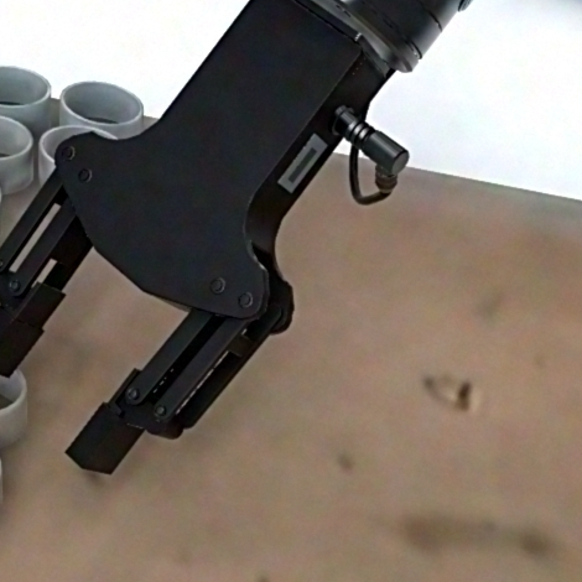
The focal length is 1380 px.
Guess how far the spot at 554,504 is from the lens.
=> 46.8 cm
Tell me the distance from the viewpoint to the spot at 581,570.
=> 45.0 cm
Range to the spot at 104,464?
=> 41.8 cm
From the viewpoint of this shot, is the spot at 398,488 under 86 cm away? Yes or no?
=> Yes
